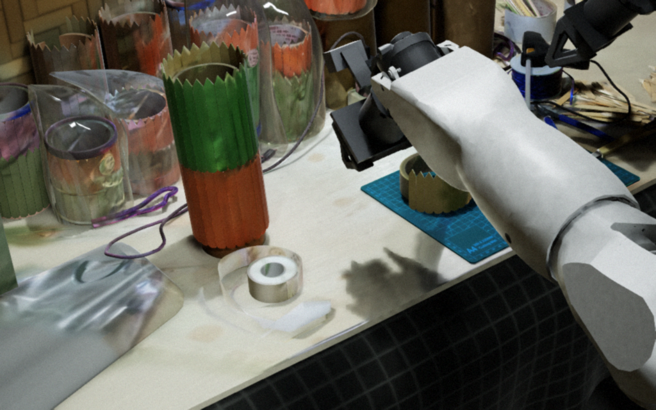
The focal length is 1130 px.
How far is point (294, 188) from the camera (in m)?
1.542
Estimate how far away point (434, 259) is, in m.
1.393
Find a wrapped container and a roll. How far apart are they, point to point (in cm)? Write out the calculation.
Wrapped container: at (80, 179), depth ≈ 143.3 cm
Roll: at (272, 274), depth ≈ 136.5 cm
Gap in the image plane ≈ 27.4 cm
Depth gap = 143.3 - 136.5 = 6.8 cm
Total distance = sqrt(gap in the image plane^2 + depth gap^2) = sqrt(27.4^2 + 6.8^2) = 28.2 cm
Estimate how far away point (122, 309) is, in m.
1.307
